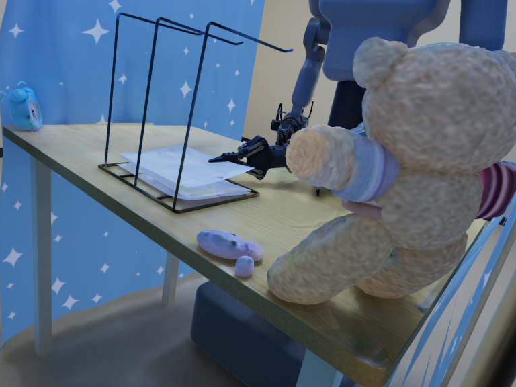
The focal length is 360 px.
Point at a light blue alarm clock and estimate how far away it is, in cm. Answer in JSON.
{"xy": [25, 117], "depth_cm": 90.3}
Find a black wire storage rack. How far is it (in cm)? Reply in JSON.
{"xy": [170, 208], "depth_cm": 58.1}
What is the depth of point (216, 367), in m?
1.250
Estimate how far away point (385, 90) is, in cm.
29.7
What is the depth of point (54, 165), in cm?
74.0
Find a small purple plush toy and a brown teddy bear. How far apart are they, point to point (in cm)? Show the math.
Small purple plush toy: at (217, 246), depth ~ 45.2 cm
Brown teddy bear: at (455, 143), depth ~ 28.3 cm
Offset across the image ~ 21.7 cm
Depth offset = 45.2 - 28.3 = 16.9 cm
Distance = sqrt(offset across the image**2 + depth offset**2) = sqrt(21.7**2 + 16.9**2) = 27.5 cm
